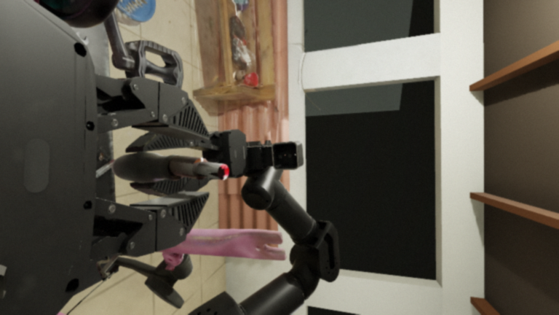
distance between the wooden bench at (231, 92) and the blue plastic basket at (143, 12): 83.2 cm.
range to the spot at pixel (84, 140): 6.5 cm.
distance from the spot at pixel (124, 97) to the spot at pixel (82, 206): 6.1 cm.
the wooden bench at (231, 92) or the blue plastic basket at (143, 12) nearer camera: The blue plastic basket.
viewer distance to the spot at pixel (172, 102): 14.0 cm.
